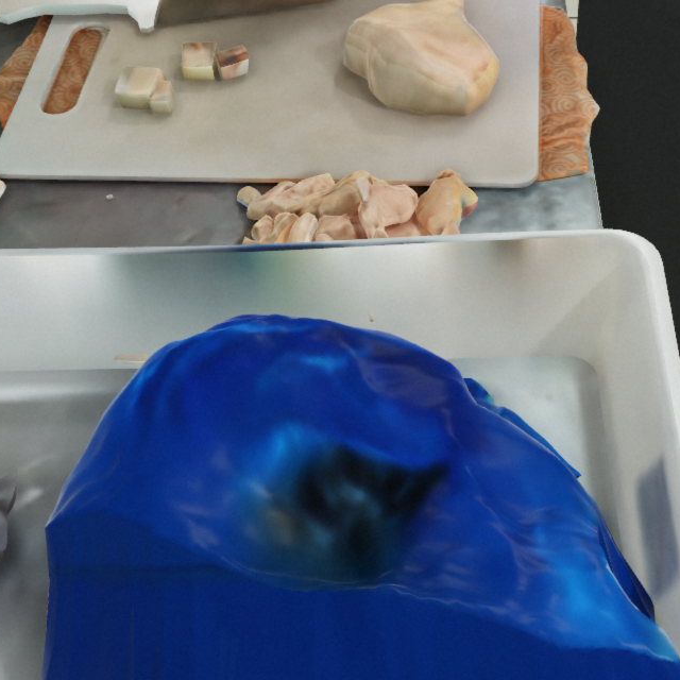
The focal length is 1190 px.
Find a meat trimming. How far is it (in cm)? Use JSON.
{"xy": [400, 210], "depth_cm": 71.8}
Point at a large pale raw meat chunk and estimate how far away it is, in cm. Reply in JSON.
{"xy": [454, 63], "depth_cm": 80.3}
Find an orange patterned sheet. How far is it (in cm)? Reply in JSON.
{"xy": [556, 133], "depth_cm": 80.2}
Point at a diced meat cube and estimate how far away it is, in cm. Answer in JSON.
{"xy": [192, 67], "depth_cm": 83.8}
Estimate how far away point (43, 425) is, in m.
0.665
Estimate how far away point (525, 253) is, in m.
0.642
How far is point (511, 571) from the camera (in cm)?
48.8
